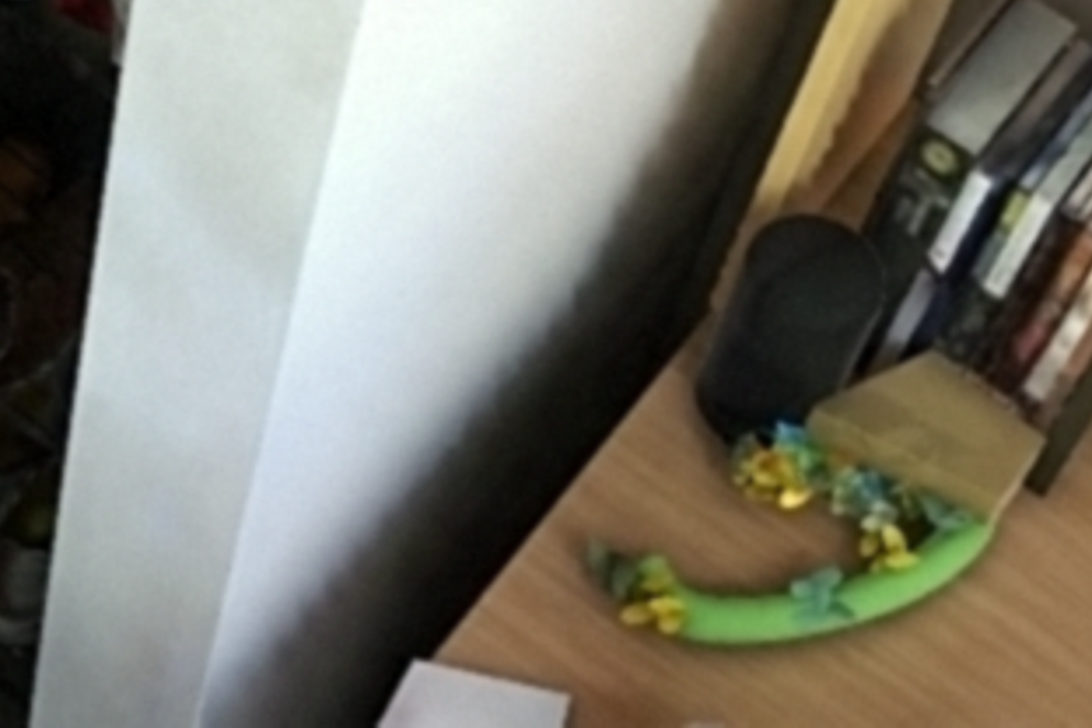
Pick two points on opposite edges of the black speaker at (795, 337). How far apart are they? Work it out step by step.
Physical size ≈ 9.6 cm
Edges: (724, 302), (853, 367)
Apparent size = √((853 - 724)² + (367 - 302)²) = 144 px
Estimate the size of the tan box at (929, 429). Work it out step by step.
Physical size ≈ 13.0 cm
Edges: (850, 387), (1023, 479)
Apparent size = √((1023 - 850)² + (479 - 387)²) = 196 px
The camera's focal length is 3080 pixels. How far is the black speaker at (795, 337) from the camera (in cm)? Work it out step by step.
Distance = focal length × physical size / apparent size = 3080 × 9.6 / 144 = 205.3 cm
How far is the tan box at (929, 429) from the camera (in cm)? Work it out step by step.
Distance = focal length × physical size / apparent size = 3080 × 13.0 / 196 = 204.3 cm
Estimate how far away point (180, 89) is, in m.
1.562
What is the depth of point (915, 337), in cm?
210.7
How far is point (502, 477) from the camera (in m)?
2.425
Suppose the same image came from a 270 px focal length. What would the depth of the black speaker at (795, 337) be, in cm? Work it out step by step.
Distance = focal length × physical size / apparent size = 270 × 9.6 / 144 = 18.0 cm
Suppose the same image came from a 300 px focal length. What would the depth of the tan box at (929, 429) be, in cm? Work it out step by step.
Distance = focal length × physical size / apparent size = 300 × 13.0 / 196 = 19.9 cm
